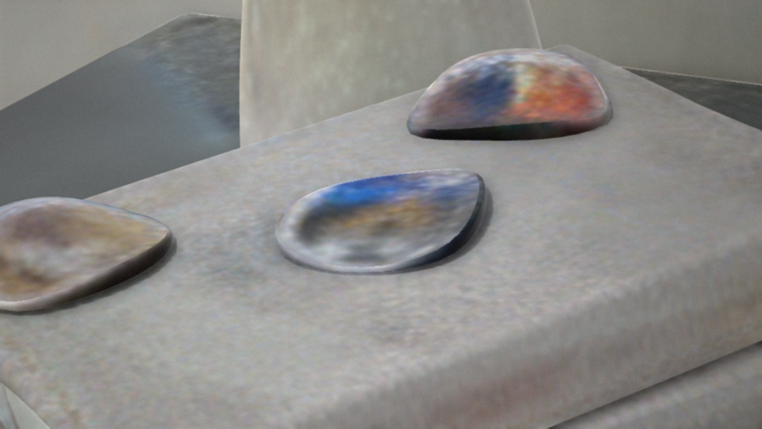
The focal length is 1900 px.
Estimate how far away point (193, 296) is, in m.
0.497
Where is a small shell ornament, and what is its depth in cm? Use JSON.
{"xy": [93, 238], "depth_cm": 52.4}
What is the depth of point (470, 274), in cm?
49.1
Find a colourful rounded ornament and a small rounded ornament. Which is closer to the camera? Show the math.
Colourful rounded ornament: pixel (540, 77), depth ≈ 58.6 cm
Small rounded ornament: pixel (385, 215), depth ≈ 52.3 cm
Compare the depths: 52.3 < 58.6
Answer: small rounded ornament
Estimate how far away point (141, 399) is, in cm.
45.2
